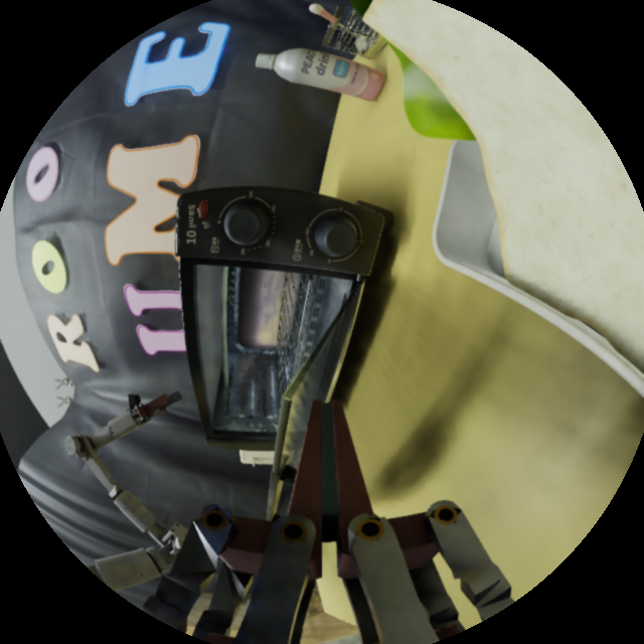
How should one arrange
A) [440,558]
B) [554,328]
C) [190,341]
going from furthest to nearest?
1. [190,341]
2. [440,558]
3. [554,328]

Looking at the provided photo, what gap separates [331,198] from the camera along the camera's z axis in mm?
176

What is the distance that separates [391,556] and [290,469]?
0.096 meters

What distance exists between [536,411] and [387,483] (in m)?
0.166

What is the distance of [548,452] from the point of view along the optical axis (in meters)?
0.061

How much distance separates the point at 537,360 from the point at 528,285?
0.161 ft

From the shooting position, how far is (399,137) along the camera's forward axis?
201 mm

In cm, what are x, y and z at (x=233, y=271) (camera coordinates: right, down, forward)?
(-16.2, -9.3, 40.3)

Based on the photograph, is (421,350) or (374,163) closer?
(421,350)

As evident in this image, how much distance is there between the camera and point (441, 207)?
0.302 ft

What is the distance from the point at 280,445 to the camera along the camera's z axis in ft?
0.288

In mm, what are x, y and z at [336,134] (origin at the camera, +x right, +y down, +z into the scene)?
(37, -474, 459)

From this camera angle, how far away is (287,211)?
174mm

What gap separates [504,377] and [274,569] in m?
0.133

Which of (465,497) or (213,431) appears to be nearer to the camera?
(465,497)

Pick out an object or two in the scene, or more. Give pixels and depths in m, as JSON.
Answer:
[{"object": "bottle", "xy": [354, 86], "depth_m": 0.219}, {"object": "black toaster oven", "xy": [243, 365], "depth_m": 0.459}]

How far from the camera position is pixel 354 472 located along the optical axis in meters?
0.060

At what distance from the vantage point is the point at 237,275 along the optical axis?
410 millimetres
